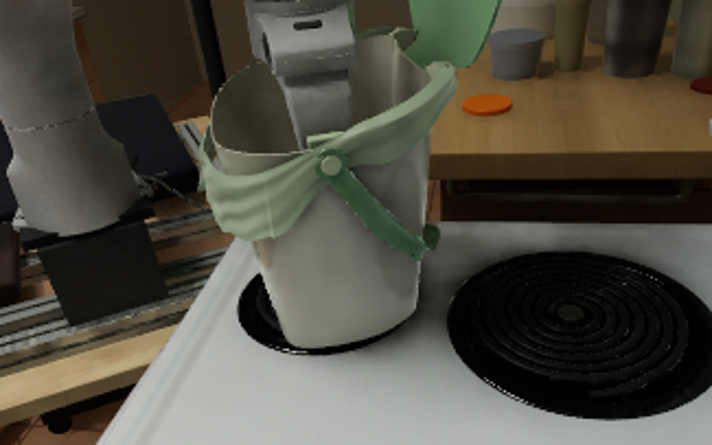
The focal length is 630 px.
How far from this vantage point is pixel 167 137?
132.5 cm

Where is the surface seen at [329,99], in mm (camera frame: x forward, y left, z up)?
(480, 19, 89)

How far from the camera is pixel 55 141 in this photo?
789mm

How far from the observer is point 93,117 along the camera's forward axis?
32.46 inches

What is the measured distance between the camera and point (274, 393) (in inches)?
21.70

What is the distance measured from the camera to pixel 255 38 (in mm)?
519

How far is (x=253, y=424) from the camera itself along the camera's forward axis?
0.52 meters

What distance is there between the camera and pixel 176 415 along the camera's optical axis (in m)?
0.54

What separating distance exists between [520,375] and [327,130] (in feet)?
0.95

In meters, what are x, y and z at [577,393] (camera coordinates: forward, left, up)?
(0.550, -0.198, -0.154)

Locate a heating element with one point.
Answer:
(564, 272)

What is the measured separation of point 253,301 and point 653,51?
88.8 cm

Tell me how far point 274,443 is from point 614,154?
66.6 cm

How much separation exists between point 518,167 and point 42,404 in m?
0.75

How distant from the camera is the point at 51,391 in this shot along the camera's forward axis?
2.720ft
